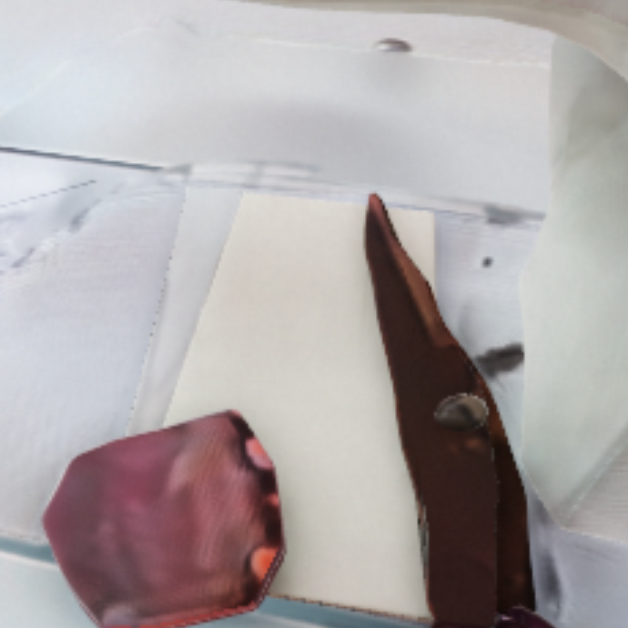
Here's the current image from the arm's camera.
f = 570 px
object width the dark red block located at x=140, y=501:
6.3 cm
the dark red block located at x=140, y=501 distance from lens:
15.9 cm
